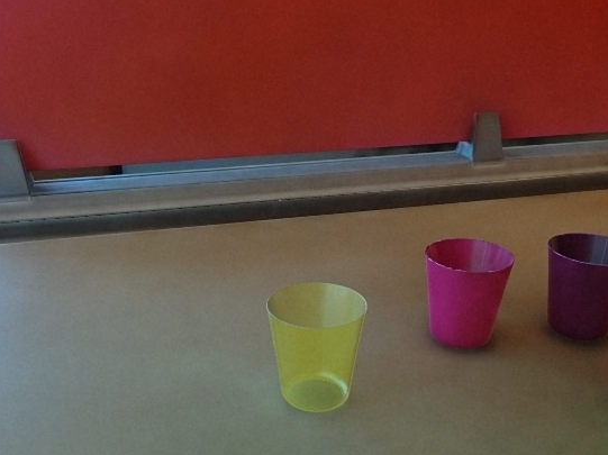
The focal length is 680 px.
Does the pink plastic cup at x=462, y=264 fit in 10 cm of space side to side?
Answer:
yep
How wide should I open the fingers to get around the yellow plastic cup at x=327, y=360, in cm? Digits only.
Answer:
6.5
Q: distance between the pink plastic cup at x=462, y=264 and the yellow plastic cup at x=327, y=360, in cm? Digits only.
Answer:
21.5
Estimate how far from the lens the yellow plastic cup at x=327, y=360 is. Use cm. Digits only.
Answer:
50.7
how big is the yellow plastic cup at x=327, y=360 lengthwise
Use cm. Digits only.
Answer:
10.6
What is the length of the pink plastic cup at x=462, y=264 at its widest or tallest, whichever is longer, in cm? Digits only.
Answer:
10.5
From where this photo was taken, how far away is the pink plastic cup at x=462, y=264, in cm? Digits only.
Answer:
65.4
